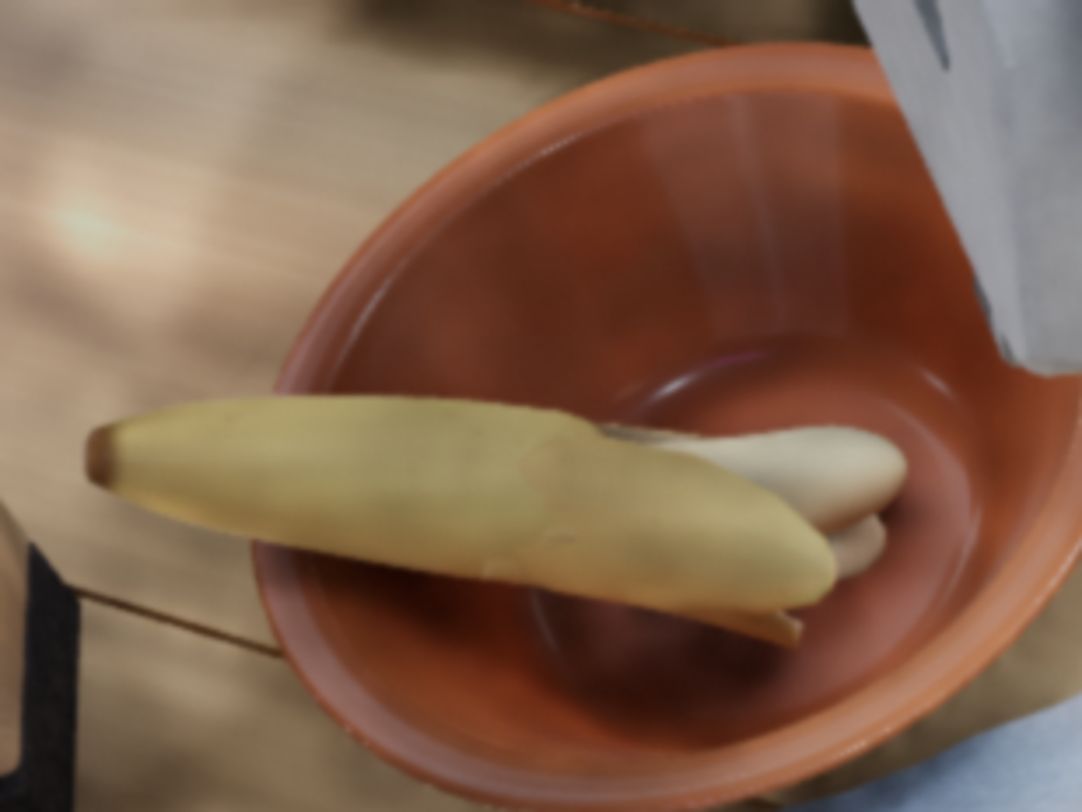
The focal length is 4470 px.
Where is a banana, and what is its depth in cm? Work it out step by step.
Location: (821, 495)
Edges: (95, 484), (885, 542)
Size in pixels = √((885 - 95)² + (542 - 484)²) = 792 px
True size ≈ 14.0 cm
Depth = focal length × true size / size in pixels = 4470 × 14.0 / 792 = 79.0 cm
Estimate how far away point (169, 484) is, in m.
0.765
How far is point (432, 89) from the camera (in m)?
0.902
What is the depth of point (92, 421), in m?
0.881
